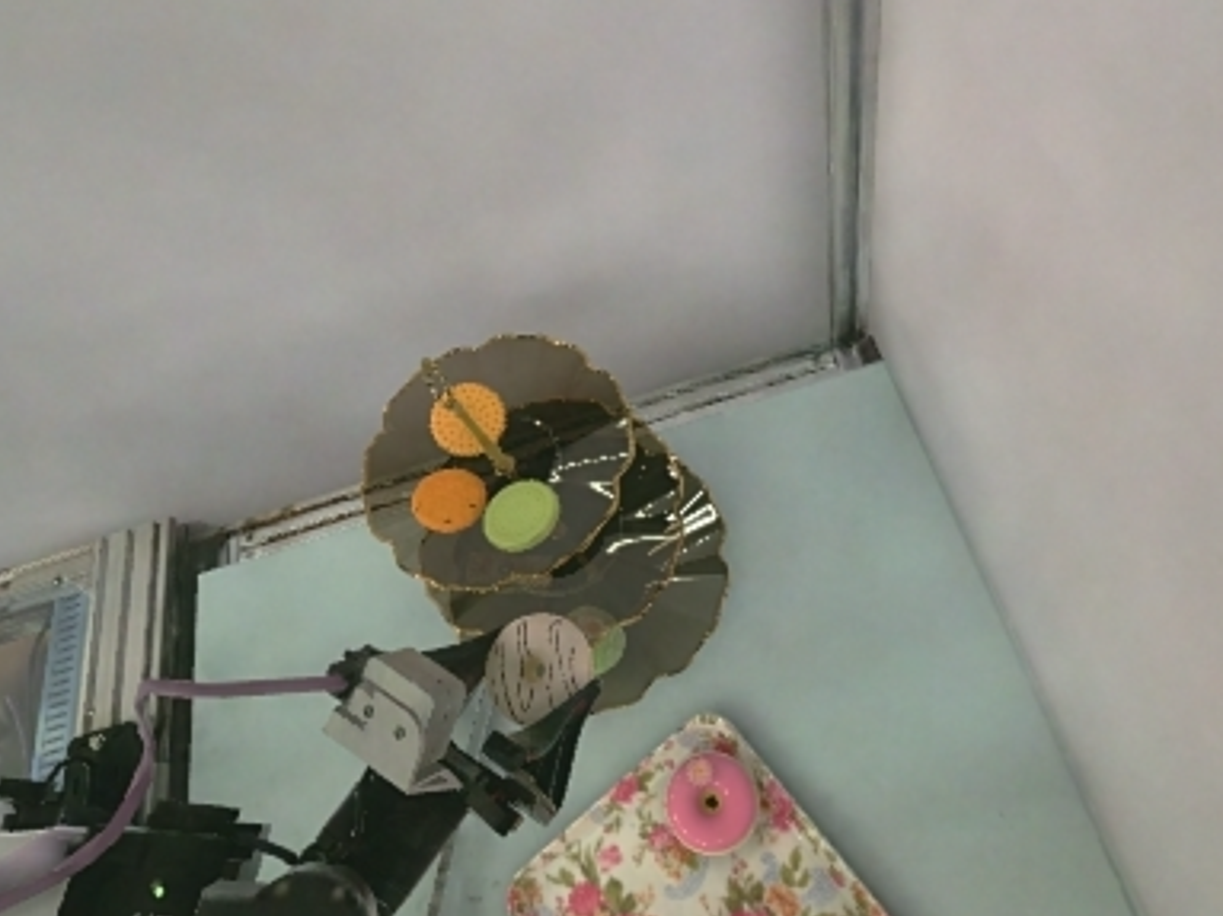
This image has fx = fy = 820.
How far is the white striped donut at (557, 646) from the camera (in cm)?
49.9
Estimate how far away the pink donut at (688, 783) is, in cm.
60.4
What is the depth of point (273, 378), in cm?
70.6
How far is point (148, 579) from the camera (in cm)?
82.7
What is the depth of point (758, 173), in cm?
62.7
